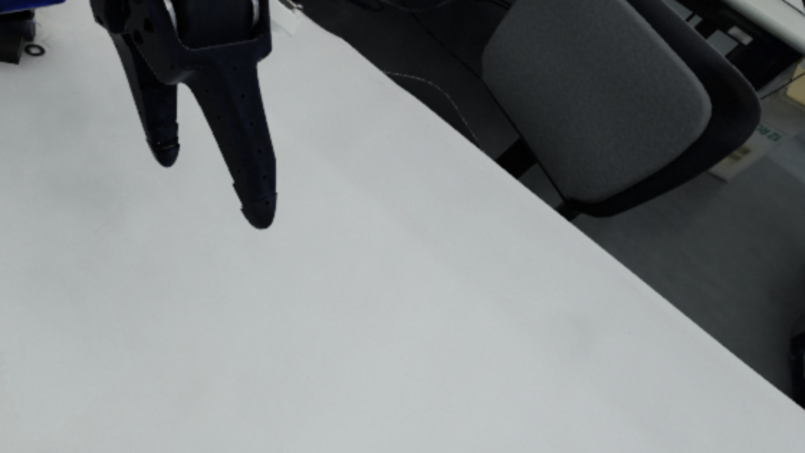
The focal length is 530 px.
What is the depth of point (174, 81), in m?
0.18
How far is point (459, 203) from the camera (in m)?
0.38
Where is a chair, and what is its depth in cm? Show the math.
Location: (574, 114)
Opposite edges: (507, 13), (687, 182)
Size in the image = sqrt((687 - 507)^2 + (182 - 13)^2) = 247 px
True size ≈ 48.5 cm
Depth = focal length * true size / size in the image = 530 * 48.5 / 247 = 104.1 cm
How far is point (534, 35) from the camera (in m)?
1.08
